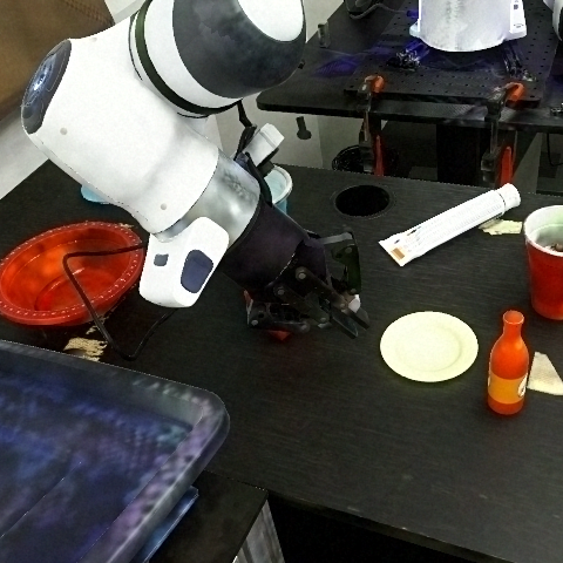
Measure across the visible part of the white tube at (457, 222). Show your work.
Real size ≈ 15.3 cm
Edges: (389, 254), (504, 201)
Apparent size = √((504 - 389)² + (254 - 201)²) = 127 px
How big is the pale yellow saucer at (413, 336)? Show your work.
Real size ≈ 9.6 cm
Edges: (380, 347), (477, 347)
Apparent size = 477 - 380 = 97 px
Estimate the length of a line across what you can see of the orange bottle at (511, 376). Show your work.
Real size ≈ 3.2 cm
Edges: (489, 373), (526, 378)
Apparent size = √((526 - 489)² + (378 - 373)²) = 37 px
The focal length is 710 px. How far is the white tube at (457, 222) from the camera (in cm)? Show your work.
Depth = focal length · real size / apparent size = 710 · 15.3 / 127 = 85.5 cm
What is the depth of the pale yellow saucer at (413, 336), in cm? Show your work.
Depth = focal length · real size / apparent size = 710 · 9.6 / 97 = 70.3 cm
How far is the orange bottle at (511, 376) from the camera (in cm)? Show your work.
Depth = focal length · real size / apparent size = 710 · 3.2 / 37 = 61.4 cm
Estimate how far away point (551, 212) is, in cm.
72.0
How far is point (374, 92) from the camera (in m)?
1.12
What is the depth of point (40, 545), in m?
0.45
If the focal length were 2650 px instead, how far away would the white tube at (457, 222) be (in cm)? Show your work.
Depth = focal length · real size / apparent size = 2650 · 15.3 / 127 = 319.3 cm
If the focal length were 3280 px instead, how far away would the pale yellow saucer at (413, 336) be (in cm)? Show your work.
Depth = focal length · real size / apparent size = 3280 · 9.6 / 97 = 324.6 cm
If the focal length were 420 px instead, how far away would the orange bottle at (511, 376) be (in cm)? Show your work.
Depth = focal length · real size / apparent size = 420 · 3.2 / 37 = 36.3 cm
